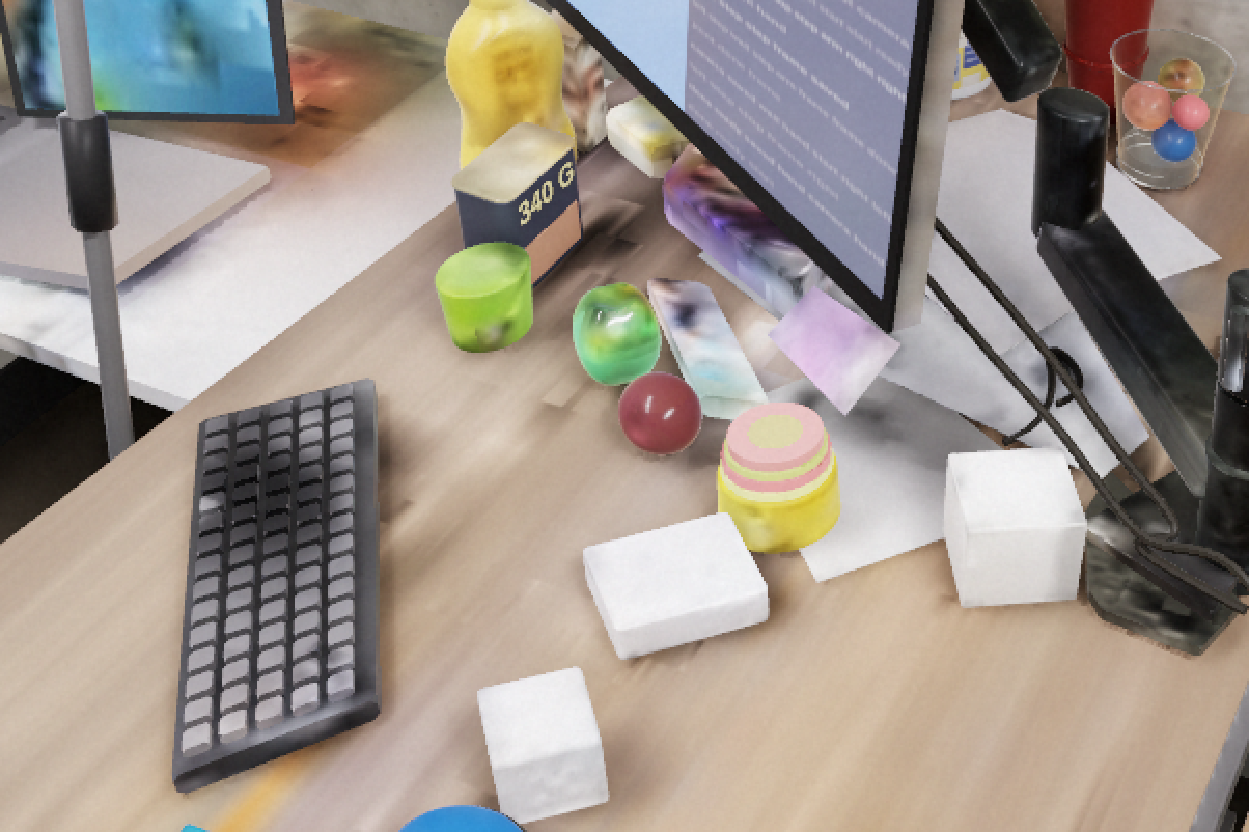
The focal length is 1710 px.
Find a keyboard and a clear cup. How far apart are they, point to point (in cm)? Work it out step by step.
Keyboard: pixel (316, 507), depth ~ 104.6 cm
Clear cup: pixel (1189, 117), depth ~ 130.2 cm
Offset across the image ~ 65.4 cm
Depth offset = 130.2 - 104.6 = 25.6 cm
Straight-line distance = sqrt(offset across the image**2 + depth offset**2) = sqrt(65.4**2 + 25.6**2) = 70.2 cm
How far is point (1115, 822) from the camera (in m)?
0.89
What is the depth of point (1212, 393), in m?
1.01
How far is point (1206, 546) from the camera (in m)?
1.00
